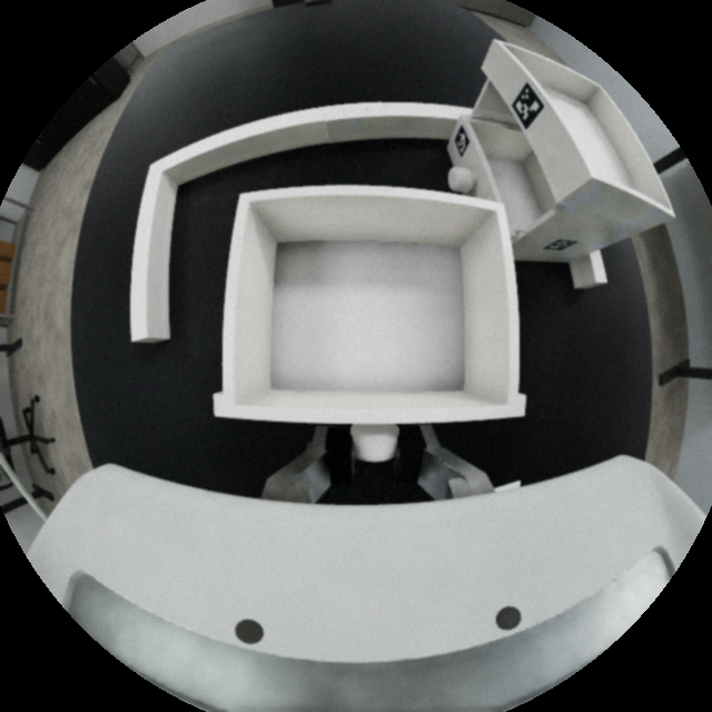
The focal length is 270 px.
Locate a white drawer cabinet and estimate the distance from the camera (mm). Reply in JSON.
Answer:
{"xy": [575, 160], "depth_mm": 61}

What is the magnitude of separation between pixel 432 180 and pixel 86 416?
0.424 meters

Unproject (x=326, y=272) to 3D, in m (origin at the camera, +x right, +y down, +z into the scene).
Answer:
(-0.014, -0.039, 0.120)

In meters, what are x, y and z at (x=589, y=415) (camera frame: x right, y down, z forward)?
(0.218, 0.056, 0.177)

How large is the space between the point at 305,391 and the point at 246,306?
0.048 m

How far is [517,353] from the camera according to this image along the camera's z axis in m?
0.081

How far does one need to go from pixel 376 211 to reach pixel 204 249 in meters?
0.160

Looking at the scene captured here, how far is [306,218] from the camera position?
9.7 cm

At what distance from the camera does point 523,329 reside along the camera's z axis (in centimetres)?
17.7

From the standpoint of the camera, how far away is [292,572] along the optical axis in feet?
0.126

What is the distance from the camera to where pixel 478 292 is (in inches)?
4.09

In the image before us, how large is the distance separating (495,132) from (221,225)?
23.4cm

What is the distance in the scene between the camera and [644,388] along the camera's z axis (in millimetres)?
175

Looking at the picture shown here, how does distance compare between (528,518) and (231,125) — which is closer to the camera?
(528,518)

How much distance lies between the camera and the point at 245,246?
83 millimetres

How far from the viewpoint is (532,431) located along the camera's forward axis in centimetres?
17.8

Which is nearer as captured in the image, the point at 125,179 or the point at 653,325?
the point at 125,179

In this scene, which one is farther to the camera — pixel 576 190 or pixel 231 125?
pixel 231 125
